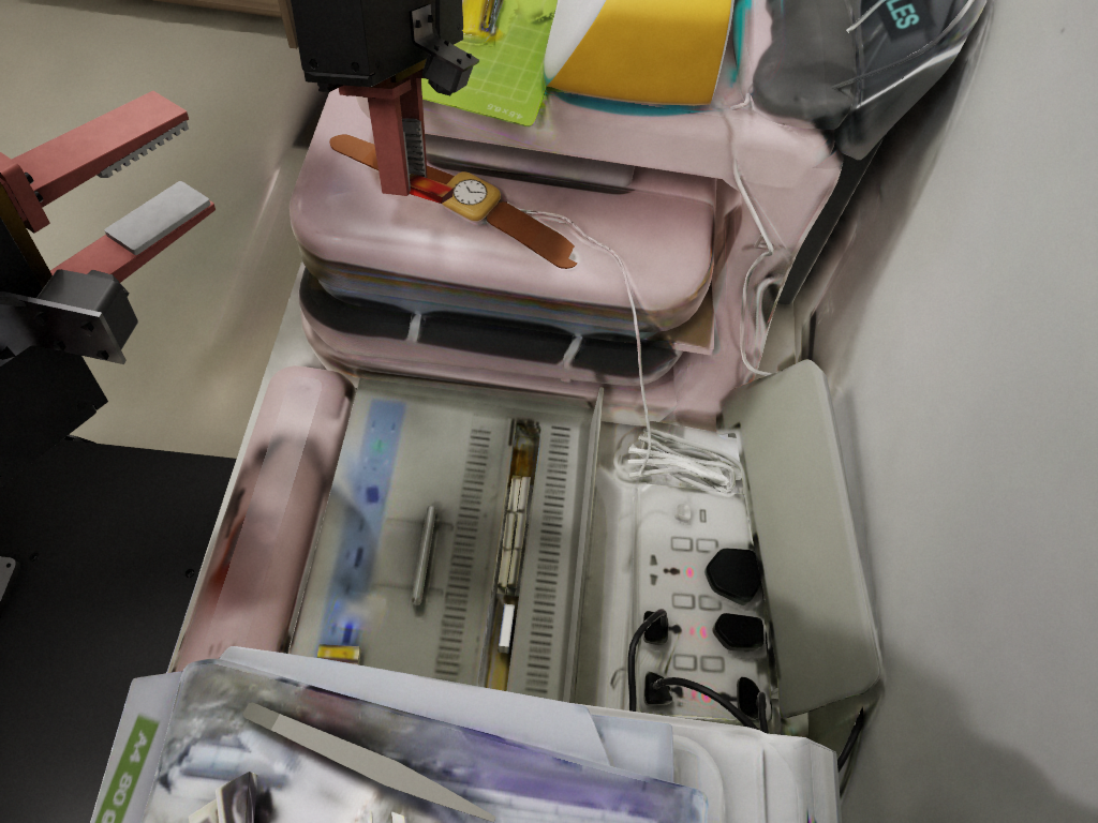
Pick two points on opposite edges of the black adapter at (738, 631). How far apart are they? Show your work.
True span ≈ 4.5 cm
Edges: (712, 630), (763, 633)
Span in the image = √((763 - 712)² + (633 - 630)²) = 51 px
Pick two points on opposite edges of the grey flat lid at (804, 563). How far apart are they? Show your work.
True span ≈ 30.5 cm
Edges: (766, 376), (833, 702)
Span in the image = √((833 - 766)² + (702 - 376)²) = 333 px
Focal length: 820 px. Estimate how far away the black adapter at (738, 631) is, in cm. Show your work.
Depth = focal length × true span / span in the image = 820 × 4.5 / 51 = 72.4 cm
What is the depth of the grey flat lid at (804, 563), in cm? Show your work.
Depth = focal length × true span / span in the image = 820 × 30.5 / 333 = 75.1 cm
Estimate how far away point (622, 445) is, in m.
0.885
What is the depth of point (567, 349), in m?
0.802
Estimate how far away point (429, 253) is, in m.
0.724
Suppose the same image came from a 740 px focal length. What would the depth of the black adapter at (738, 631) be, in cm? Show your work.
Depth = focal length × true span / span in the image = 740 × 4.5 / 51 = 65.3 cm
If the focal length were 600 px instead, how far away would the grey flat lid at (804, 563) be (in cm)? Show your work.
Depth = focal length × true span / span in the image = 600 × 30.5 / 333 = 55.0 cm
